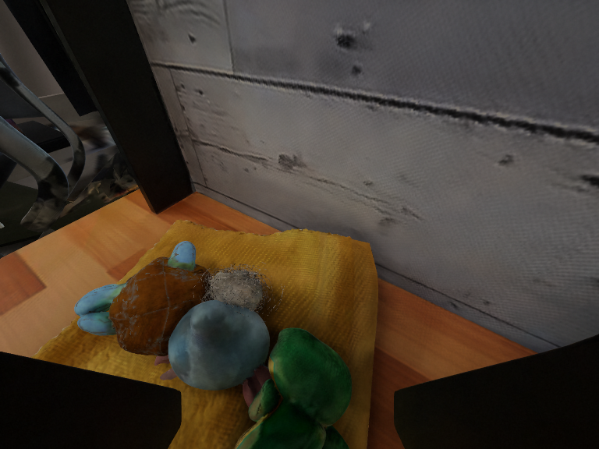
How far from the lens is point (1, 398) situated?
1.19 inches

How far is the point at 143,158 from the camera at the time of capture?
19.5cm

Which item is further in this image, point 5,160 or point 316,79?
point 5,160

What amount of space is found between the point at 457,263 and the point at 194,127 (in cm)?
22.0

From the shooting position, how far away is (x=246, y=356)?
0.093 metres

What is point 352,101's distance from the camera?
110 mm

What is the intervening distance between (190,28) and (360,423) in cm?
23.4

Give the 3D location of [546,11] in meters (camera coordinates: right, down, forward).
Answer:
(0.074, -0.064, 0.066)

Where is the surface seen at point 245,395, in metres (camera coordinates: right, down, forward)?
(-0.023, 0.073, 0.094)

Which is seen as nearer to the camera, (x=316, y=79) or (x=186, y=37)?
(x=316, y=79)

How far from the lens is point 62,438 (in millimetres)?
38

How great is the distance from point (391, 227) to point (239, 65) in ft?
0.446

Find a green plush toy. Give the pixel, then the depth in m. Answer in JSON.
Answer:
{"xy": [290, 404], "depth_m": 0.087}

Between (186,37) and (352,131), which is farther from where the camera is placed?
(186,37)

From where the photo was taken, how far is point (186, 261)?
4.82 inches

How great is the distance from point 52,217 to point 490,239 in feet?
2.536

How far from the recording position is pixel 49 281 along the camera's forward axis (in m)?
0.170

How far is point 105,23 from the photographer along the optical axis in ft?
0.476
